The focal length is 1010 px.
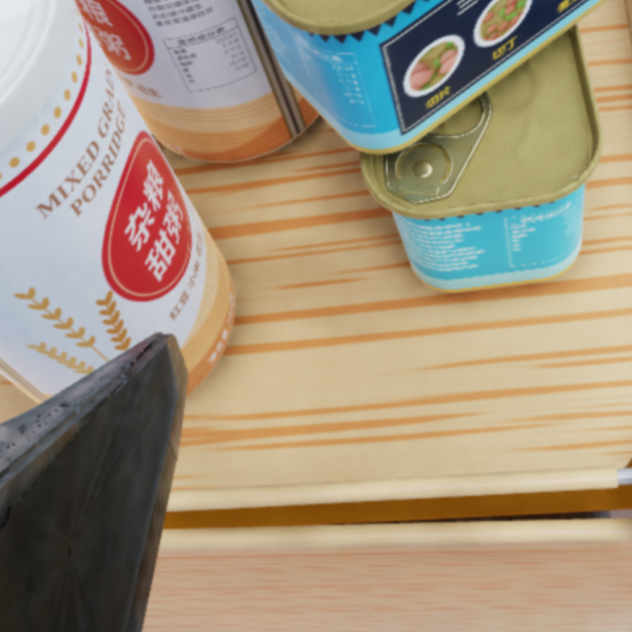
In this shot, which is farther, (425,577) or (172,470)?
(425,577)

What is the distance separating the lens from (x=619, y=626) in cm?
40.7

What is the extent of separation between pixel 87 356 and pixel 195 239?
38 millimetres

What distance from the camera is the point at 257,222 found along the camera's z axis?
29.2 cm

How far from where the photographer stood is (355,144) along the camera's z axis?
0.225 metres

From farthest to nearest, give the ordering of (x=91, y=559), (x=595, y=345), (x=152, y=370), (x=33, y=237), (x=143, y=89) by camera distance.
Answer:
(x=143, y=89) > (x=595, y=345) > (x=33, y=237) > (x=152, y=370) > (x=91, y=559)

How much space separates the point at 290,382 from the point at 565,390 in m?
0.071

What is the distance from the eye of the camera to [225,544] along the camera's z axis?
25.5 centimetres

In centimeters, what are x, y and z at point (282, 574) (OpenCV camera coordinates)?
(-1.0, 7.6, 29.9)

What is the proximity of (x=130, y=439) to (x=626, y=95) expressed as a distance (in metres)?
0.207

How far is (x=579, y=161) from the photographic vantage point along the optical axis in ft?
0.723

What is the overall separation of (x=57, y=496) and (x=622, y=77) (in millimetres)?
232

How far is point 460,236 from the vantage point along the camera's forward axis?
236 mm

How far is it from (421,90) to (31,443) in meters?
0.135

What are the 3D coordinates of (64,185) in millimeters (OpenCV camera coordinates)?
(-46, -24, 188)

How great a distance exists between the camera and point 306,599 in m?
0.342

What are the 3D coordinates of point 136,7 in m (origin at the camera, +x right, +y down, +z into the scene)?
(-0.043, -0.073, 0.240)

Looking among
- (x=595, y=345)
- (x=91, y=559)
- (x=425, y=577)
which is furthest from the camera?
(x=425, y=577)

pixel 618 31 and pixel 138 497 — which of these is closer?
pixel 138 497

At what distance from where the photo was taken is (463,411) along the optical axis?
0.829ft

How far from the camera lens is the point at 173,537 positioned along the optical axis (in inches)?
10.16

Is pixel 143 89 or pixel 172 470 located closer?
pixel 172 470

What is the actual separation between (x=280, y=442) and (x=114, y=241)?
7.7 cm
